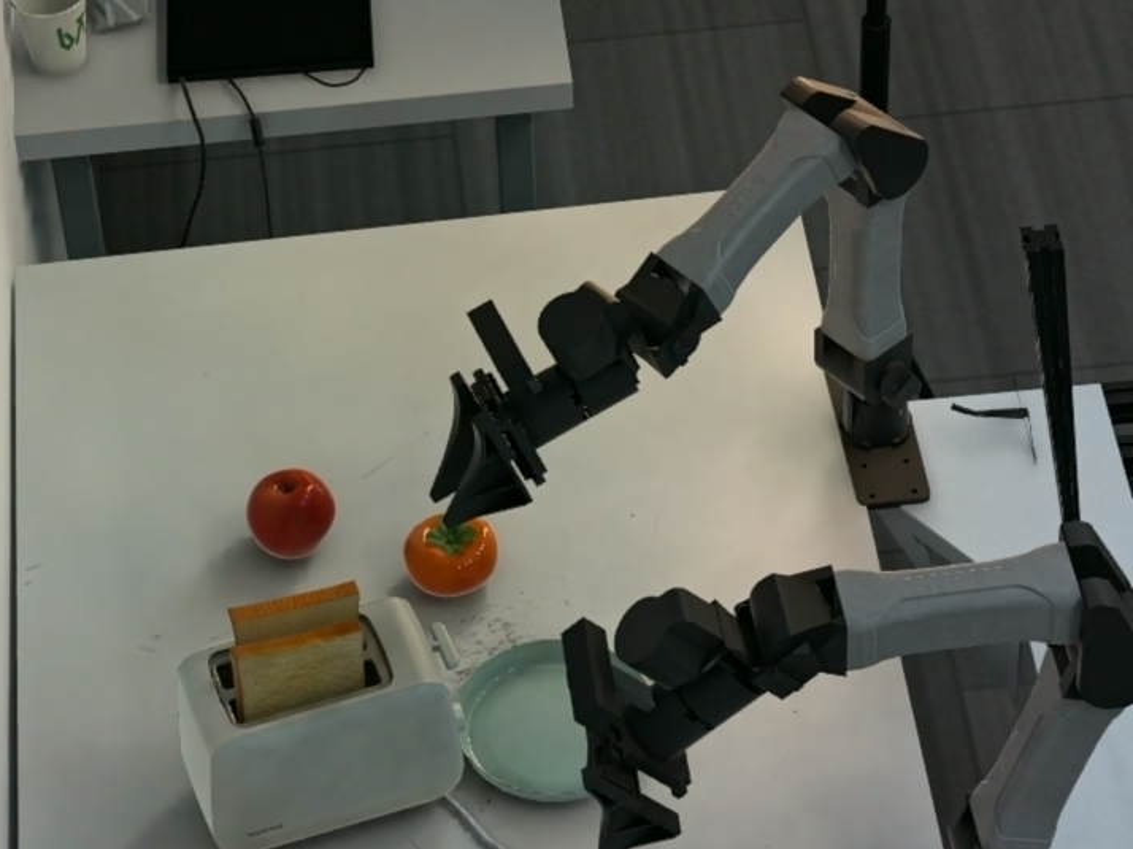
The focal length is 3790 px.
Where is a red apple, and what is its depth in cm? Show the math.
Position in the image: (292, 529)
Opposite edges: (258, 544), (322, 480)
Span in pixels = sqrt((322 - 258)^2 + (544 - 480)^2) = 91 px
Actual span ≈ 8.4 cm
Depth = focal length * actual span / span in pixels = 3790 * 8.4 / 91 = 349.8 cm
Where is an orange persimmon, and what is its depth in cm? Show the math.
Position in the image: (440, 560)
Opposite edges: (403, 554), (497, 554)
Span in pixels = 497 - 403 = 94 px
Actual span ≈ 8.7 cm
Depth = focal length * actual span / span in pixels = 3790 * 8.7 / 94 = 350.8 cm
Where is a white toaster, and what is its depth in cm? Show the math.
Position in the image: (259, 779)
Opposite edges: (184, 762), (447, 687)
Span in pixels = sqrt((447 - 184)^2 + (762 - 687)^2) = 273 px
Actual span ≈ 24.6 cm
Depth = focal length * actual span / span in pixels = 3790 * 24.6 / 273 = 341.5 cm
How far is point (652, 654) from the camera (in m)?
2.867
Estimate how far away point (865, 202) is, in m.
3.339
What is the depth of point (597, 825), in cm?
331.0
